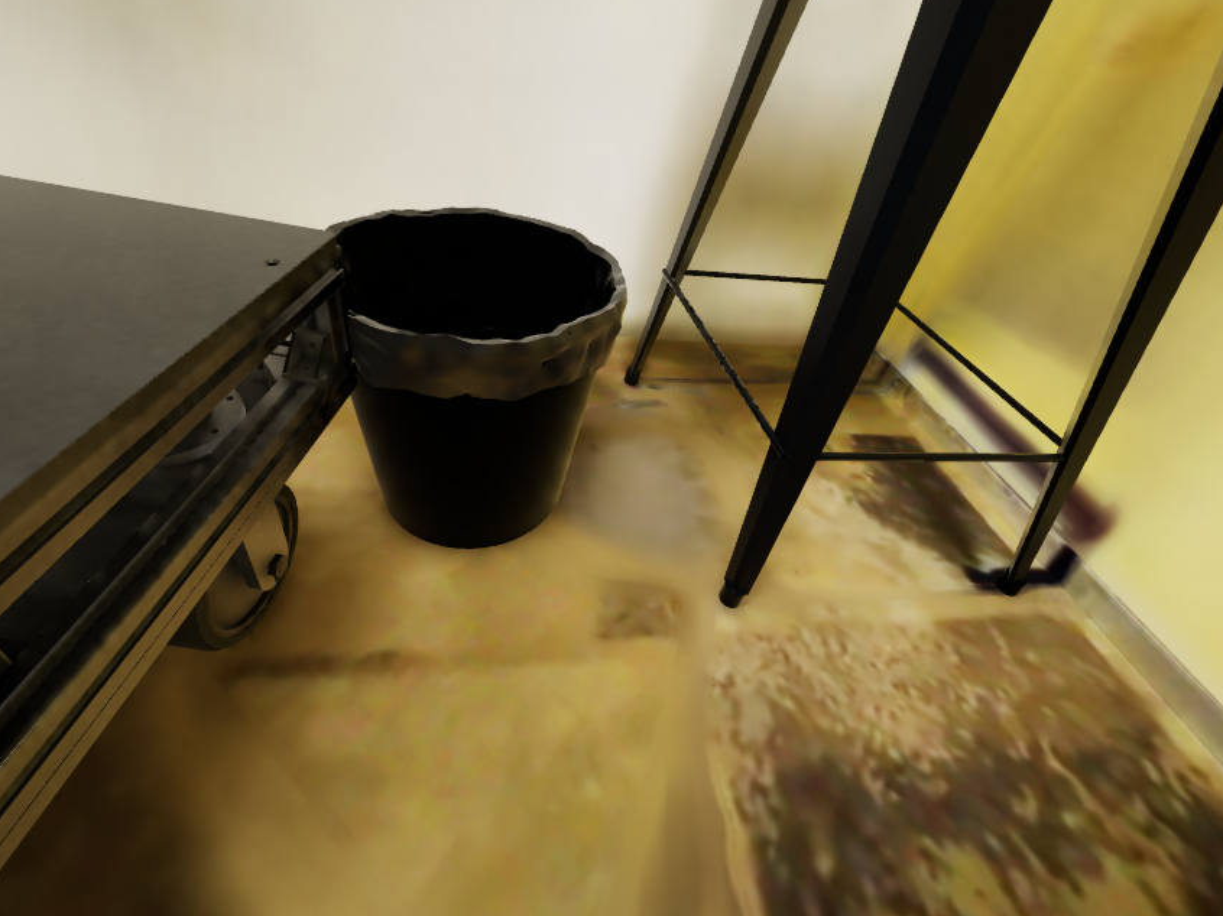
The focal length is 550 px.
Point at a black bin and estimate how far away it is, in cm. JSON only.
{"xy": [493, 367], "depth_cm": 44.6}
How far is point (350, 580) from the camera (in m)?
0.585
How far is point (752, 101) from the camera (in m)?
0.641
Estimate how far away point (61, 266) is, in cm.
31.2
